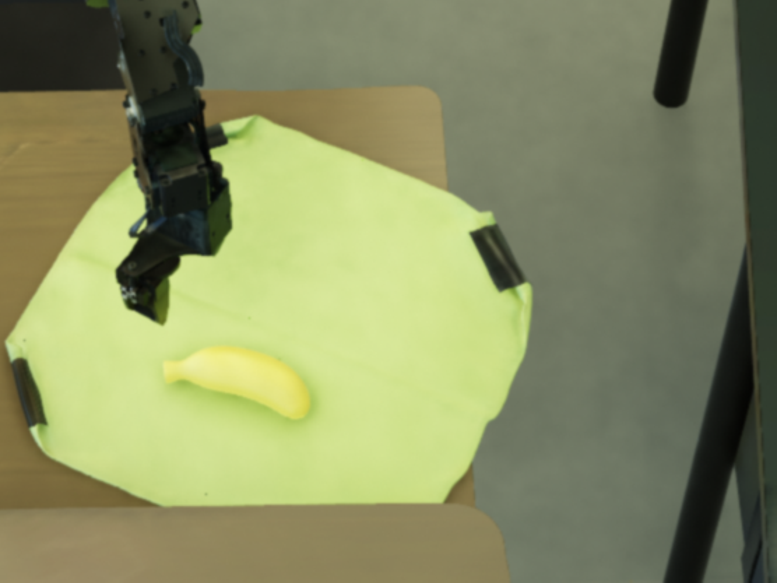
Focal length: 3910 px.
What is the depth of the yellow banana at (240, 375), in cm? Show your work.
Real size ≈ 8.2 cm
Edge pixels: (184, 359), (308, 394)
Size in the image = √((308 − 184)² + (394 − 359)²) = 129 px
Depth = focal length × real size / size in the image = 3910 × 8.2 / 129 = 248.5 cm
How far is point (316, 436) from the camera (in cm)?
247.3
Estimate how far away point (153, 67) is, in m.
2.28
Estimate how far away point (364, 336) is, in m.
2.51
